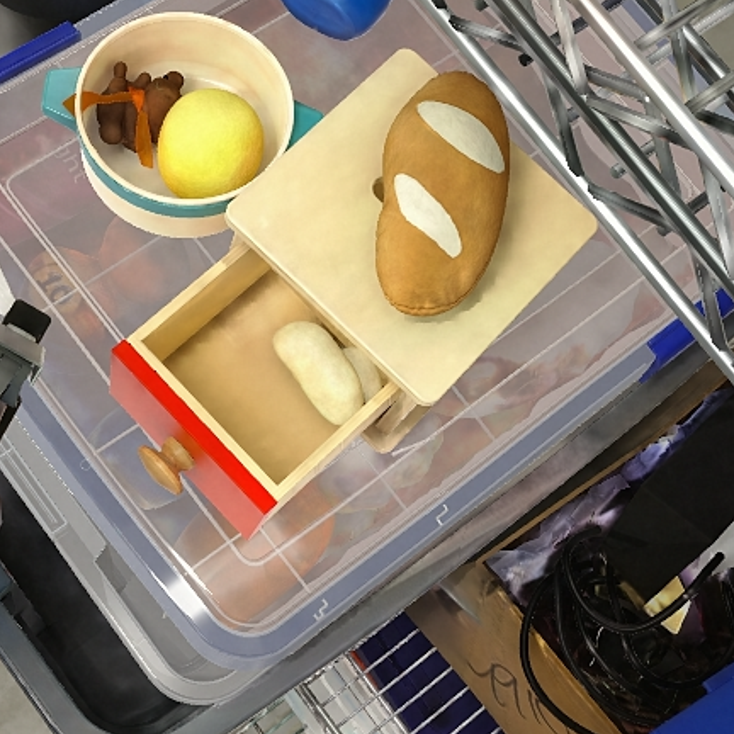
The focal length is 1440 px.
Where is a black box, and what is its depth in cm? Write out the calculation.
Location: (712, 473)
Opposite edges: (656, 469), (721, 534)
Size in pixels = sqrt((721 - 656)**2 + (534 - 469)**2) = 92 px
Physical size ~ 5.7 cm
Depth = focal length * physical size / size in pixels = 1440 * 5.7 / 92 = 89.2 cm
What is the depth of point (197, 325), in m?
0.811
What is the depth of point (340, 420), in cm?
80.0
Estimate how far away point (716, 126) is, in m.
0.370
